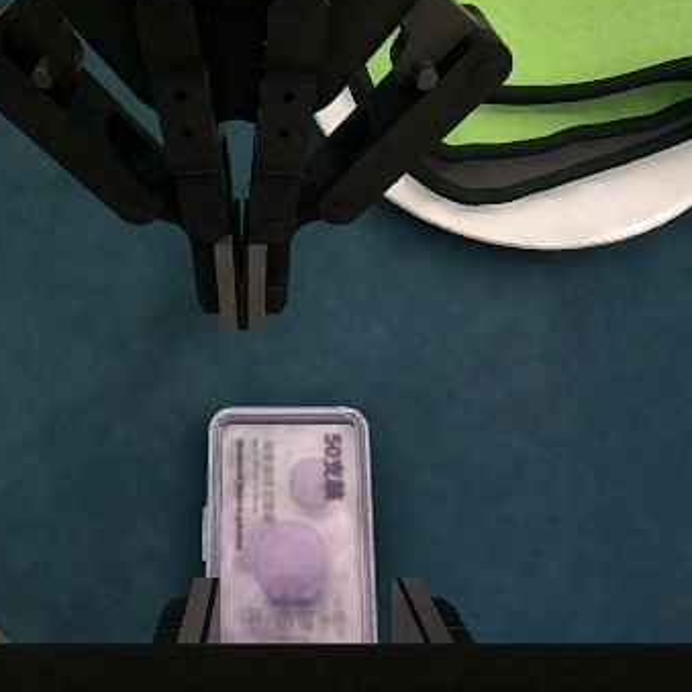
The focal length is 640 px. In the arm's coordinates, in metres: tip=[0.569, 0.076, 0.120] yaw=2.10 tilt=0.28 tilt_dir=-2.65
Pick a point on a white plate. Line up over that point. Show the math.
White plate: at (635, 190)
Spot straight below the gripper: (297, 585)
Gap right in the picture ≈ 0.142 m
Gap up in the picture ≈ 0.146 m
Picture right, in the arm's axes = (cos(yaw), sin(yaw)) = (cos(2.10), sin(2.10)) = (-0.505, 0.863)
Picture up, in the arm's axes = (-sin(yaw), cos(yaw)) = (-0.863, -0.505)
Move = gap right × picture right + gap up × picture up = 0.142 × (-0.505, 0.863) + 0.146 × (-0.863, -0.505) = (-0.198, 0.049) m
Target = tip + move = (0.569, 0.076) + (-0.198, 0.049) = (0.371, 0.125) m
Distance to move = √((-0.198)² + 0.049²) = 0.204 m
Lined up to begin with (within 0.02 m)? 0.204 ≥ 0.02, so no
